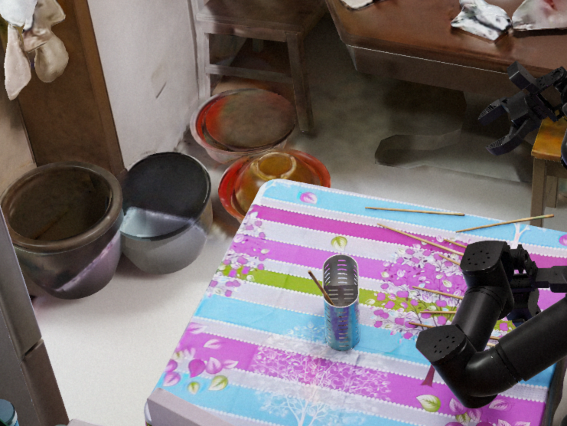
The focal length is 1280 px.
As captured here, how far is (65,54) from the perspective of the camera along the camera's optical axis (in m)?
3.57

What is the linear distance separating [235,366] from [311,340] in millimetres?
173

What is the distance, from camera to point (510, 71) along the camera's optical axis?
2.77 m

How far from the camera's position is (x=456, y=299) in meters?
2.77

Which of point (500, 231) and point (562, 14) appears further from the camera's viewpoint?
point (562, 14)

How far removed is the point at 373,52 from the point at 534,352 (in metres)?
1.55

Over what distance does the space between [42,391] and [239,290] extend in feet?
2.07

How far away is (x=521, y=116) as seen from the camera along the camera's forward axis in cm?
281.8

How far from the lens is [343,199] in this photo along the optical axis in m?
3.03

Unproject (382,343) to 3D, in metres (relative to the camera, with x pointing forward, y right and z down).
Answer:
(2.696, 0.210, 0.275)

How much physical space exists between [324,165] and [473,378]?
82.11 inches

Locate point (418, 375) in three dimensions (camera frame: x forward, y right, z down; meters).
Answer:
(2.628, 0.277, 0.334)

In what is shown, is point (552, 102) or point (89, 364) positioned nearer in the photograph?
point (552, 102)

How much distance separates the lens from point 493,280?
2385 millimetres

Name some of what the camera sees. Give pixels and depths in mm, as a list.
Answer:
- perforated metal utensil holder [343,303]: 2693 mm

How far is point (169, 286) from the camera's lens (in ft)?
12.65

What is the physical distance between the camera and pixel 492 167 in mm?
4015

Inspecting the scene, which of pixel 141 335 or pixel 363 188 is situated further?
pixel 363 188
